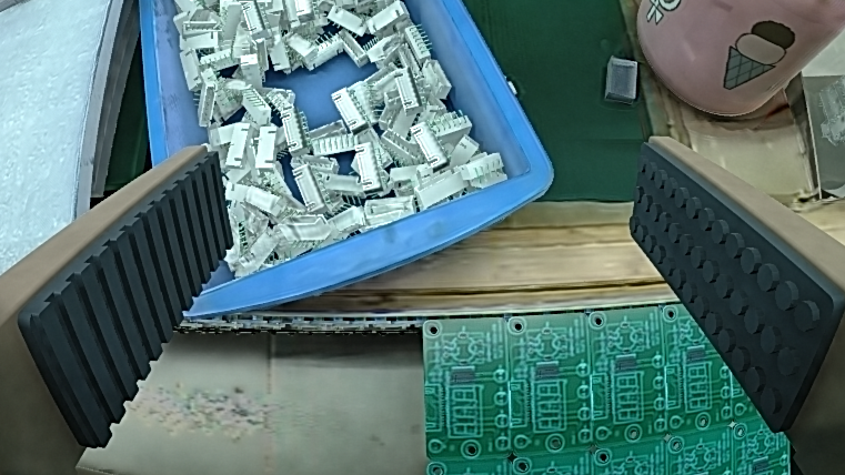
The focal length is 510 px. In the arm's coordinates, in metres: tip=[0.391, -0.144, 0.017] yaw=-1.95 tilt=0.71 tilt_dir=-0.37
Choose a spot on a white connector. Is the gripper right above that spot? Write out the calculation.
White connector: pixel (235, 92)
Spot straight below the gripper: (431, 237)
Gap right in the picture ≈ -0.091 m
Gap up in the picture ≈ 0.081 m
Picture right, in the arm's axes = (cos(yaw), sin(yaw)) = (cos(-1.95), sin(-1.95)) = (-0.370, -0.929)
Picture up, in the arm's axes = (-sin(yaw), cos(yaw)) = (0.929, -0.370)
Move = gap right × picture right + gap up × picture up = -0.091 × (-0.370, -0.929) + 0.081 × (0.929, -0.370) = (0.109, 0.055) m
New position = tip + move = (0.391, -0.144) + (0.109, 0.055) = (0.500, -0.089) m
Length of the move = √(0.109² + 0.055²) = 0.122 m
Lined up (within 0.02 m)? 0.122 ≥ 0.02, so no
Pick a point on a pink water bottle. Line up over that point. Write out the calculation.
Pink water bottle: pixel (693, 11)
Spot straight below the gripper: (431, 237)
Gap right in the picture ≈ 0.115 m
Gap up in the picture ≈ 0.098 m
Picture right, in the arm's axes = (cos(yaw), sin(yaw)) = (cos(-1.95), sin(-1.95)) = (-0.370, -0.929)
Picture up, in the arm's axes = (-sin(yaw), cos(yaw)) = (0.929, -0.370)
Move = gap right × picture right + gap up × picture up = 0.115 × (-0.370, -0.929) + 0.098 × (0.929, -0.370) = (0.048, -0.143) m
New position = tip + move = (0.391, -0.144) + (0.048, -0.143) = (0.439, -0.287) m
Length of the move = √(0.048² + (-0.143)²) = 0.151 m
Already lined up (within 0.02 m)? 0.151 ≥ 0.02, so no
